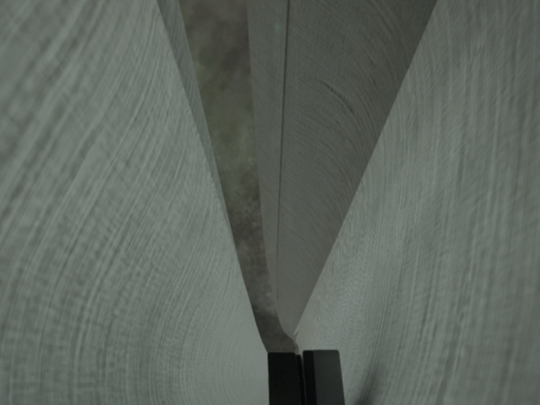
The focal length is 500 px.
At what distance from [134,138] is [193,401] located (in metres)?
0.105

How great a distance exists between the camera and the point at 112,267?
78 millimetres

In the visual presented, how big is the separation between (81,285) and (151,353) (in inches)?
1.81

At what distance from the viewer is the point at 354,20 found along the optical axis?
14.8 cm

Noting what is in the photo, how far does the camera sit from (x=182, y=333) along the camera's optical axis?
13.8 cm

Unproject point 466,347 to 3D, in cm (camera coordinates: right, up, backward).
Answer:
(2.1, -1.5, -5.3)

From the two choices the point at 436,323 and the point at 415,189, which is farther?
the point at 415,189

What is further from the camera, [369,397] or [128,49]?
[369,397]

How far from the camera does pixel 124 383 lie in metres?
0.090

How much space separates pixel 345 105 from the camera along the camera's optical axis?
0.188 meters

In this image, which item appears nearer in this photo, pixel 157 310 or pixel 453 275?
pixel 453 275

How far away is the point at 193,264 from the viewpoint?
0.411 ft

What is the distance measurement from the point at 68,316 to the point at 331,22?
4.93 inches

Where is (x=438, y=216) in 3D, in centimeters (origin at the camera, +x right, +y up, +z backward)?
(2.7, -0.2, -7.9)

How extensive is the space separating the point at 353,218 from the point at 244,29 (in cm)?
182.3

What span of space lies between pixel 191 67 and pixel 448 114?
54mm

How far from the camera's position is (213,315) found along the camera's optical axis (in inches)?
6.97

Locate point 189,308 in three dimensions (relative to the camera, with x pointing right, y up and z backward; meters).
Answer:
(-0.022, -0.029, -0.138)

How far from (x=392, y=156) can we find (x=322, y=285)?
252 millimetres

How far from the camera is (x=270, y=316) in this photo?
1543mm

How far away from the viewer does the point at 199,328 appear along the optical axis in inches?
6.27

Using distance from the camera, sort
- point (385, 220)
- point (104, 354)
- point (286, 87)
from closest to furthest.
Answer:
point (104, 354) < point (385, 220) < point (286, 87)

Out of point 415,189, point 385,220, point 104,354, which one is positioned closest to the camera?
point 104,354
